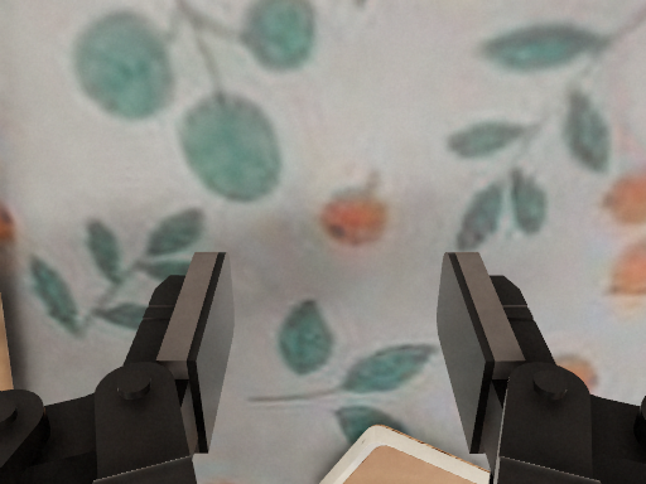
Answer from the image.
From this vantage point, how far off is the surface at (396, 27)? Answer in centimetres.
17.6 cm

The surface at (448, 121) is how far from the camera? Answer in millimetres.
189 mm

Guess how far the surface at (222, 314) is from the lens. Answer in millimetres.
130 mm

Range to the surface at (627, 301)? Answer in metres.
0.219 m

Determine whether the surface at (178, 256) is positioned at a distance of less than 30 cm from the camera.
Yes

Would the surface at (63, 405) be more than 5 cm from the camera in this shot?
Yes

